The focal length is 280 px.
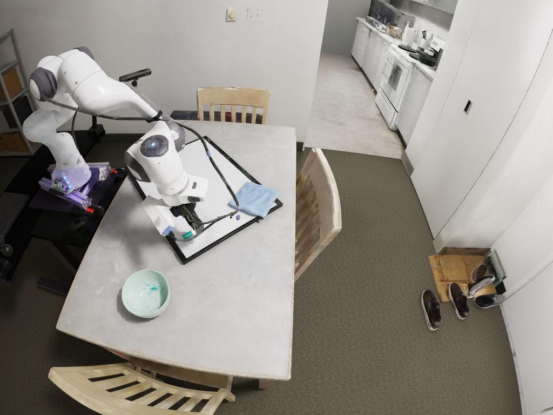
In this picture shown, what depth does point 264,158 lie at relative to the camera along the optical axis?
124.5cm

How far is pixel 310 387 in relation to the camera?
1.23 m

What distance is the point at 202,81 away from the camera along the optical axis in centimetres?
206.9

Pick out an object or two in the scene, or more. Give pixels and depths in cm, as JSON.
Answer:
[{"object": "blue cloth", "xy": [253, 203], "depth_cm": 99.4}, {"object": "chair", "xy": [315, 166], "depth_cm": 109.9}, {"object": "green bowl", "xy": [136, 290], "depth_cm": 74.2}, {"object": "trainer", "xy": [461, 300], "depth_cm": 150.4}, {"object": "tilted shoe", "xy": [487, 280], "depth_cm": 156.3}]

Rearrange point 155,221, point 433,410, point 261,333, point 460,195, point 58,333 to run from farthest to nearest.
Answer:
point 460,195 → point 58,333 → point 433,410 → point 261,333 → point 155,221

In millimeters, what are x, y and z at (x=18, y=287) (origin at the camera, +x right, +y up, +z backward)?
(-1922, -596, -1339)

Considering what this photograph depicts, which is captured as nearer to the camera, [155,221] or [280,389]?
[155,221]

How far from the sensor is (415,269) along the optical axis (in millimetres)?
1768

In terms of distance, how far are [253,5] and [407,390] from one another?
2.68 metres

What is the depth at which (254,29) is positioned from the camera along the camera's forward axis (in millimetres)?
1743

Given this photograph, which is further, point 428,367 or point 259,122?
point 259,122

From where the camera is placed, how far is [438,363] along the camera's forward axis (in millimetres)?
1302

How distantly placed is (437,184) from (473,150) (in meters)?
0.49

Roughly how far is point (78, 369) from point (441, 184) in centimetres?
238.1

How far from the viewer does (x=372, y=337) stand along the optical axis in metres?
1.43

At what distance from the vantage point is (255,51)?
1872 mm

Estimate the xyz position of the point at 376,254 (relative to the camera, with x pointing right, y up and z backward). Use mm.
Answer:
(708, -334, -1838)

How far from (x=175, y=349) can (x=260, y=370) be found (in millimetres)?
241
